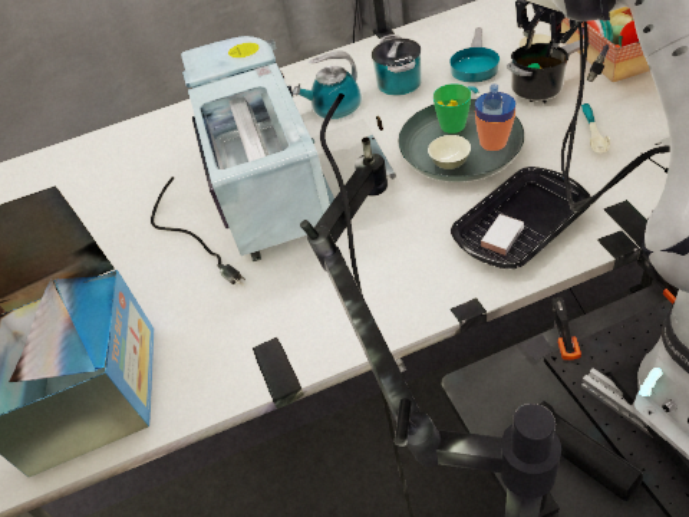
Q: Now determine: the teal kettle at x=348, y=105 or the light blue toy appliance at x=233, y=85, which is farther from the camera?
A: the teal kettle
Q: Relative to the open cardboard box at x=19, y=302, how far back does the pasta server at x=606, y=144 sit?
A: ~0.22 m
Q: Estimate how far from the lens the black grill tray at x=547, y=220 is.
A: ~1.16 m
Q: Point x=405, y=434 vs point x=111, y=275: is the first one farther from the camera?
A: no
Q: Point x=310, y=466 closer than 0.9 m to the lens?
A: no
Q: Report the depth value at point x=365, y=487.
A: ~1.69 m
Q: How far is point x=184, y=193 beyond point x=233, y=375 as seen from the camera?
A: ~0.32 m
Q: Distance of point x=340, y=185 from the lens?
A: ~0.61 m
